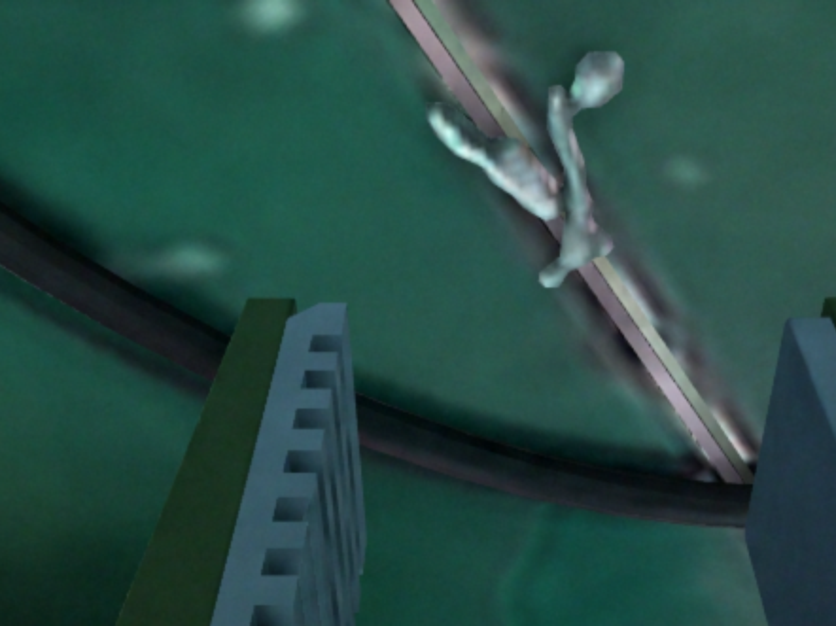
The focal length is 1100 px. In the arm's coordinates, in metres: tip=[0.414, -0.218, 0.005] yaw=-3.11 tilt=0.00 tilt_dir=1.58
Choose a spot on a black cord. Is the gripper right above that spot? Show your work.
Black cord: pixel (0, 227)
Going straight down, the gripper lands at: (533, 173)
Error right in the image ≈ -0.059 m
Error up in the image ≈ -0.006 m
Image right, in the arm's axes = (cos(yaw), sin(yaw)) = (cos(-3.11), sin(-3.11)) = (-1.000, -0.032)
Image up, in the arm's axes = (-sin(yaw), cos(yaw)) = (0.032, -1.000)
Move = error right * image right + error up * image up = -0.059 * (-1.000, -0.032) + (-0.006) * (0.032, -1.000) = (0.059, 0.008) m
Goal = tip + move = (0.414, -0.218) + (0.059, 0.008) = (0.473, -0.210) m
Length of the move = sqrt(0.059^2 + 0.008^2) = 0.060 m
Lined up (within 0.02 m)? 0.060 >= 0.02, so no
